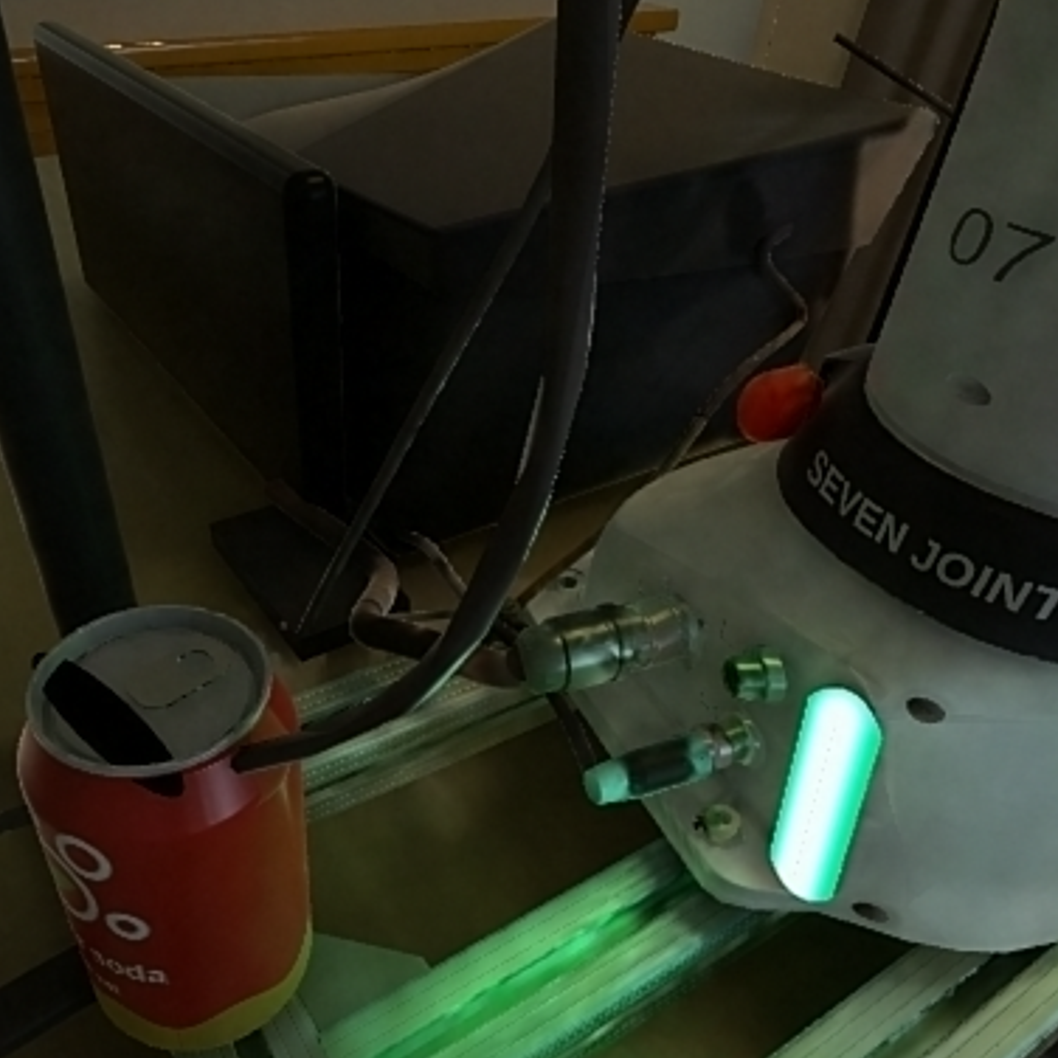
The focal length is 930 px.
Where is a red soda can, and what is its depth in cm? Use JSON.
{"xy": [164, 730], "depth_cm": 20.1}
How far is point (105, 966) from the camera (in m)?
0.23
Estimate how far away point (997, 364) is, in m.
0.20
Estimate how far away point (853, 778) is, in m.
0.25
